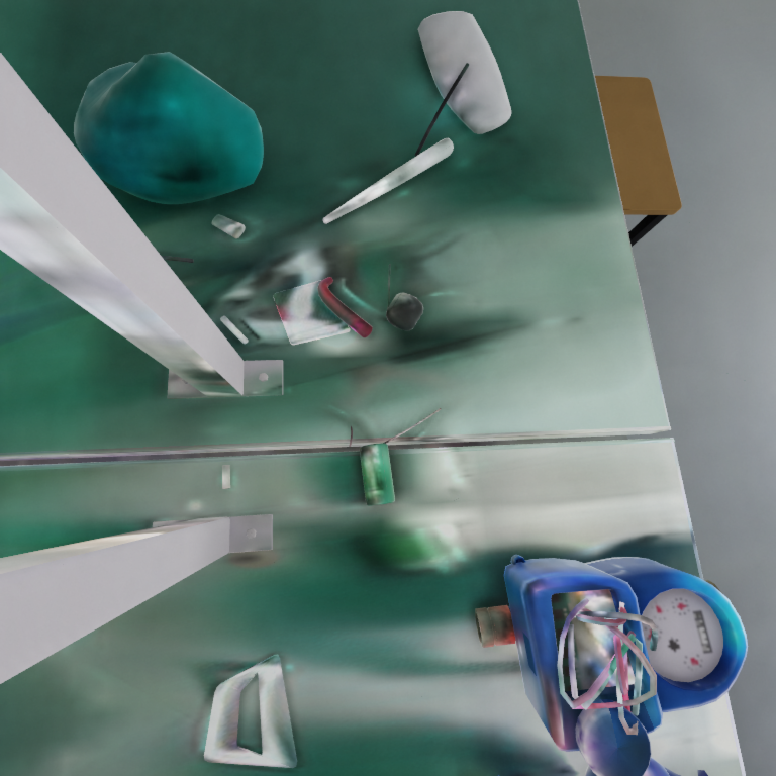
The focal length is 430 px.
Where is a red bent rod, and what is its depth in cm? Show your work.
Pixel: (357, 320)
Endpoints: (320, 282), (365, 337)
Apparent size = √((365 - 320)² + (337 - 282)²) = 71 px
Actual size ≈ 7.1 cm
Distance = focal length × actual size / apparent size = 430 × 7.1 / 71 = 43.0 cm
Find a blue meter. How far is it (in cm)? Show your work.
Pixel: (583, 623)
Endpoints: (534, 708), (675, 569)
Apparent size = √((675 - 534)² + (708 - 569)²) = 198 px
Actual size ≈ 13.6 cm
Distance = focal length × actual size / apparent size = 430 × 13.6 / 198 = 29.5 cm
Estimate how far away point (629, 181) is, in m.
0.89
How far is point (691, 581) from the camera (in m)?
0.29
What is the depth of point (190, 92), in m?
0.36
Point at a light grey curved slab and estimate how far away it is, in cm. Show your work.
Pixel: (463, 33)
Endpoints: (442, 13), (489, 131)
Apparent size = √((489 - 442)² + (131 - 13)²) = 127 px
Actual size ≈ 15.4 cm
Distance = focal length × actual size / apparent size = 430 × 15.4 / 127 = 52.1 cm
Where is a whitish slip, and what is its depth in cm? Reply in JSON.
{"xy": [317, 321], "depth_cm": 42.4}
